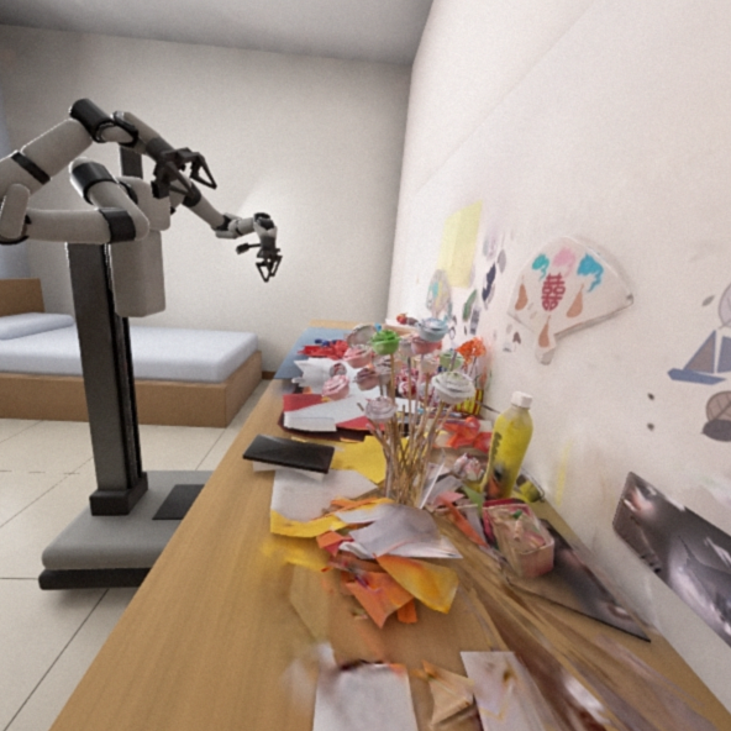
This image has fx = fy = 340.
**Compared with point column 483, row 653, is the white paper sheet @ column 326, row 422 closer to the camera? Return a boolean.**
false

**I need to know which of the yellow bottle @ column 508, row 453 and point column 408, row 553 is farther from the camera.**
the yellow bottle @ column 508, row 453

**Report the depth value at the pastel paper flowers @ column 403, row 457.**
56 centimetres

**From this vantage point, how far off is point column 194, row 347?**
245 centimetres

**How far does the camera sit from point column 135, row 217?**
86 centimetres

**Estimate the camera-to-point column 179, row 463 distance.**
189 centimetres

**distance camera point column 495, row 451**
58 centimetres

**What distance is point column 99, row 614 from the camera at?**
110 centimetres

